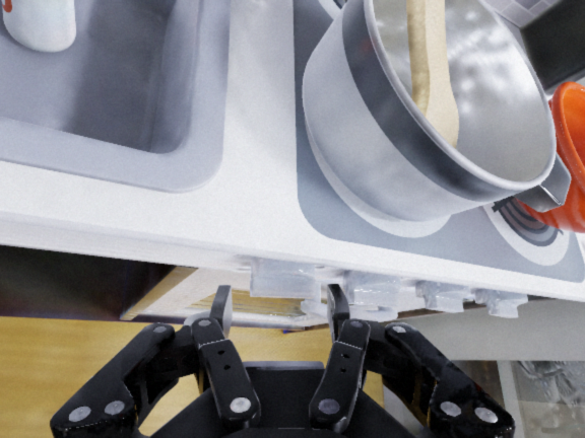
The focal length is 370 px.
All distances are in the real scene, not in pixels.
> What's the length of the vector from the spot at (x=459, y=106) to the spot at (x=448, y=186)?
Straight line: 113 mm.
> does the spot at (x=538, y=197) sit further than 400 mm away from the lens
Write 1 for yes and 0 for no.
0
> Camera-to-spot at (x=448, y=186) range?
Depth: 156 mm.
